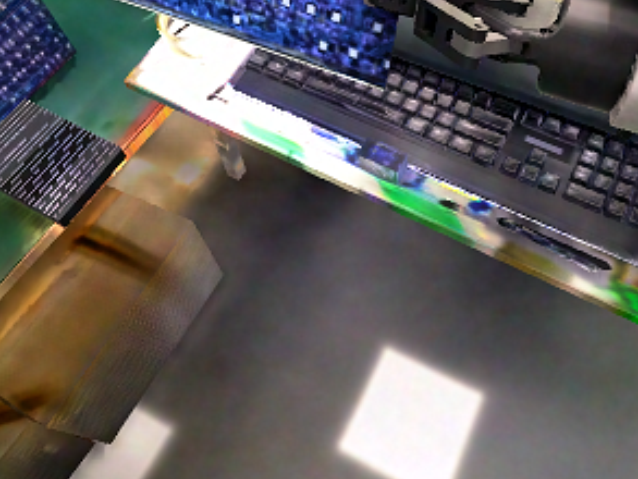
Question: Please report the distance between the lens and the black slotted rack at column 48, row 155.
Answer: 89.4 centimetres

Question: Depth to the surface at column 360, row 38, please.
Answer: 41.6 centimetres

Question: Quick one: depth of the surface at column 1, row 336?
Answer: 104.2 centimetres

